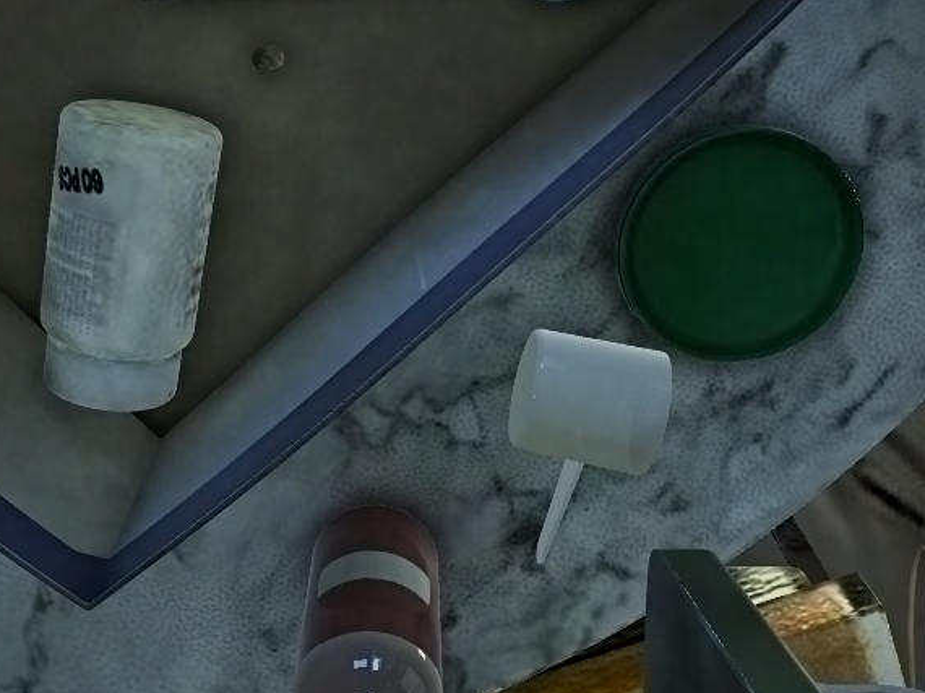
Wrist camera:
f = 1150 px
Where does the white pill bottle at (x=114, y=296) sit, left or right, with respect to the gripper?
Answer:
I'd say left.
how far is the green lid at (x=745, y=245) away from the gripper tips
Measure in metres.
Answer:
Distance is 0.311 metres.
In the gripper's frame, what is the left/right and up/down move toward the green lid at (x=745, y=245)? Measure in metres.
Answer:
The alignment correction needed for the green lid at (x=745, y=245) in the gripper's frame is 0.137 metres to the right and 0.016 metres up.
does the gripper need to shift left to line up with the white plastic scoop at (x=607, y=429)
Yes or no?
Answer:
No
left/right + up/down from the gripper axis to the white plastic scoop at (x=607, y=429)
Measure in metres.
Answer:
Move 0.085 metres to the right and 0.044 metres down.
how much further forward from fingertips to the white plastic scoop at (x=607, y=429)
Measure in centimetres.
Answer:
25.1 centimetres.
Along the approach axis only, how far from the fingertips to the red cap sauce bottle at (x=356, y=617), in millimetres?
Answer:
Something like 225 millimetres.
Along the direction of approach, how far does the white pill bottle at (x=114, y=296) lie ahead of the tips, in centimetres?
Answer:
Approximately 23.2 centimetres.
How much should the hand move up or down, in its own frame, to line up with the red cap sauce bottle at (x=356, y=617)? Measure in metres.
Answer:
The TCP, moving up or down in gripper coordinates to center on the red cap sauce bottle at (x=356, y=617), needs to go 0.101 metres down.
